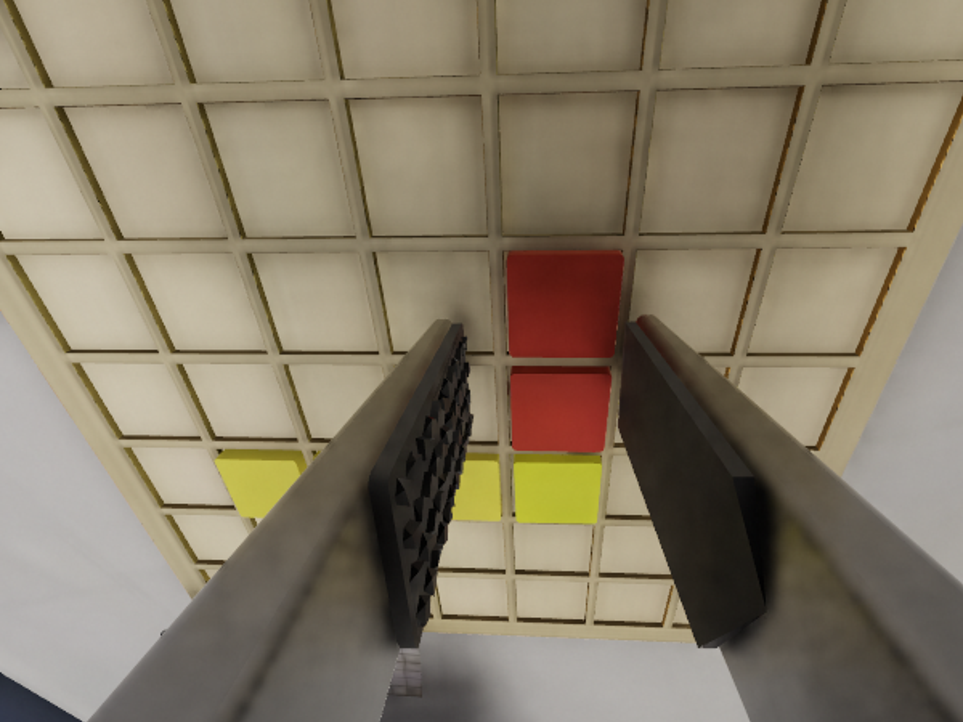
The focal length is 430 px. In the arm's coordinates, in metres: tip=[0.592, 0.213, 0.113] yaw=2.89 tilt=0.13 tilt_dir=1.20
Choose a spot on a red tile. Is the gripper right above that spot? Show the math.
Red tile: at (541, 302)
Where the gripper would land: (543, 346)
Gap right in the image ≈ 0.000 m
Gap up in the image ≈ 0.011 m
Image right, in the arm's axes = (cos(yaw), sin(yaw)) = (cos(2.89), sin(2.89)) = (-0.969, 0.249)
Image up, in the arm's axes = (-sin(yaw), cos(yaw)) = (-0.249, -0.969)
Move = gap right · image right + gap up · image up = 0.000 · (-0.969, 0.249) + 0.011 · (-0.249, -0.969) = (-0.003, -0.011) m
Target = tip + move = (0.592, 0.213) + (-0.003, -0.011) = (0.589, 0.202) m
Length of the move = √((-0.003)² + (-0.011)²) = 0.011 m
Lined up (within 0.02 m)? 0.011 < 0.02, so yes
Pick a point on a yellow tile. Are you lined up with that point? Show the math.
Yellow tile: at (556, 478)
Where the gripper would land: (543, 346)
Gap right in the image ≈ 0.004 m
Gap up in the image ≈ -0.043 m
Image right, in the arm's axes = (cos(yaw), sin(yaw)) = (cos(2.89), sin(2.89)) = (-0.969, 0.249)
Image up, in the arm's axes = (-sin(yaw), cos(yaw)) = (-0.249, -0.969)
Move = gap right · image right + gap up · image up = 0.004 · (-0.969, 0.249) + (-0.043) · (-0.249, -0.969) = (0.007, 0.043) m
Target = tip + move = (0.592, 0.213) + (0.007, 0.043) = (0.599, 0.256) m
Length of the move = √(0.007² + 0.043²) = 0.044 m
Lined up (within 0.02 m)? 0.044 ≥ 0.02, so no
